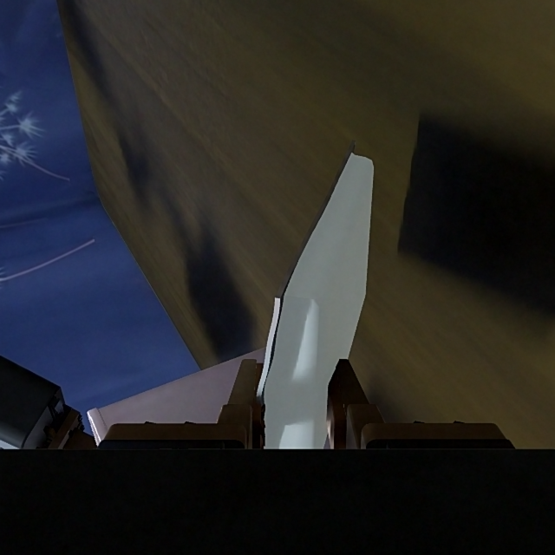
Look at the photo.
Exercise: find the lateral displacement from the fingertips to the spot at pixel (359, 159).

Right 2.2 cm.

For the spot at pixel (488, 82), what's the left/right correction for the gripper?

Right 5.9 cm.

fingertips to the spot at pixel (448, 199) under 13 cm?

Yes.

What's the image-vertical offset of the spot at pixel (488, 82) from the gripper's line in the wrist camera?

Up 8.5 cm.

how far forward must the claw go to be level with the spot at pixel (359, 159)

Roughly 4.1 cm.

